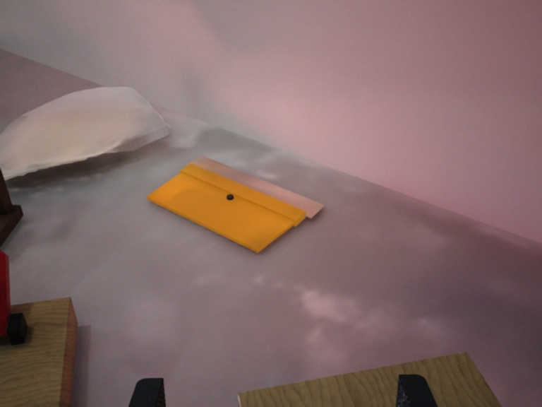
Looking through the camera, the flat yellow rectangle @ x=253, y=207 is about 63.8 cm away.
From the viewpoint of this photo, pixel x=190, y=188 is 66.9 cm away.
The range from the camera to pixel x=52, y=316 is 45.4 cm.
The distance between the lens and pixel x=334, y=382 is 29.6 cm.
